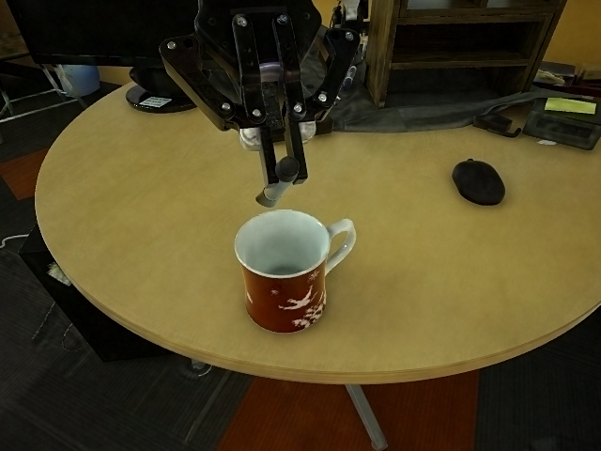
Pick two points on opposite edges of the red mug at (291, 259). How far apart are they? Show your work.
Real span ≈ 12.7 cm
Edge pixels: (280, 333), (299, 211)
Span in the image = √((299 − 280)² + (333 − 211)²) = 123 px
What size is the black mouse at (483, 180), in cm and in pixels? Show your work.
Real span ≈ 6.3 cm
Edge pixels: (459, 193), (498, 173)
Span in the image = √((498 − 459)² + (193 − 173)²) = 44 px
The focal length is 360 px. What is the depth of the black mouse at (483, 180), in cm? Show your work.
Depth = focal length × real span / span in the image = 360 × 6.3 / 44 = 51.5 cm
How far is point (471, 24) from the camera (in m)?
0.756
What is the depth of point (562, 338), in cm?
117.1
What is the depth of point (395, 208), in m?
0.528
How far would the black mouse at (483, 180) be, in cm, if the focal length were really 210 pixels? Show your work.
Depth = focal length × real span / span in the image = 210 × 6.3 / 44 = 30.1 cm
